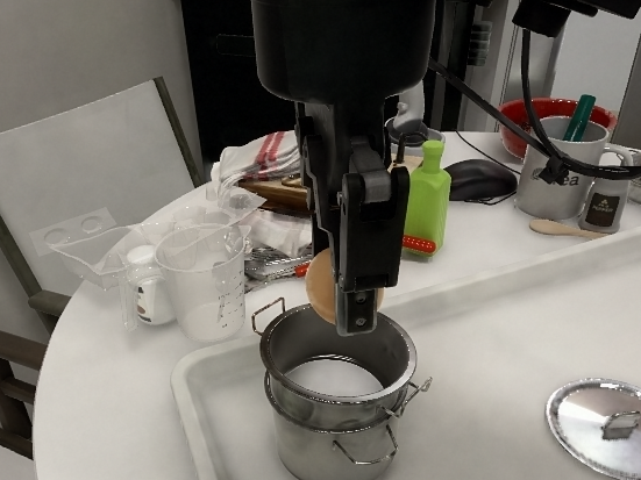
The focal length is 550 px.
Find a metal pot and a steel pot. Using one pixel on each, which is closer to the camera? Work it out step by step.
Metal pot: at (364, 364), depth: about 40.4 cm
Steel pot: at (333, 459), depth: about 35.2 cm
Depths: 35.2 < 40.4
Answer: steel pot
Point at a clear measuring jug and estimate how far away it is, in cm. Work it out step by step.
Location: (192, 287)
Edges: (117, 276), (244, 285)
Span in the image = sqrt((244 - 117)^2 + (285 - 276)^2) = 127 px
Physical span: about 10.9 cm
Distance from the camera = focal length * physical span / span in the image = 550 * 10.9 / 127 = 47.2 cm
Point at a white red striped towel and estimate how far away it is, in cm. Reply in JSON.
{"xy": [279, 152], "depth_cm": 66.0}
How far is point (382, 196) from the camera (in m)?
0.211
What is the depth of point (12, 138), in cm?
91.7
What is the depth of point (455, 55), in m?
1.122
